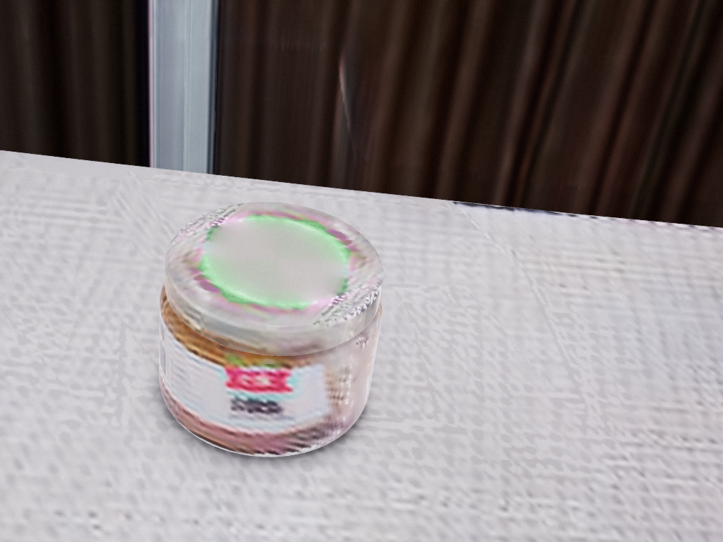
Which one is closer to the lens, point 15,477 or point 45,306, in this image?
The nearer to the camera, of point 15,477 and point 45,306, is point 15,477.
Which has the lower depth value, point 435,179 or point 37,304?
Of point 435,179 and point 37,304, the camera is closer to point 37,304.
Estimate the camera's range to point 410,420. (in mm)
The distance between the lens and point 410,420 is 442 mm.
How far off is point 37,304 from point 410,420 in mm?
The segment joining point 410,420 and point 37,304 has a length of 172 mm.
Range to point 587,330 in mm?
From the look of it, point 587,330 is 505 mm from the camera.
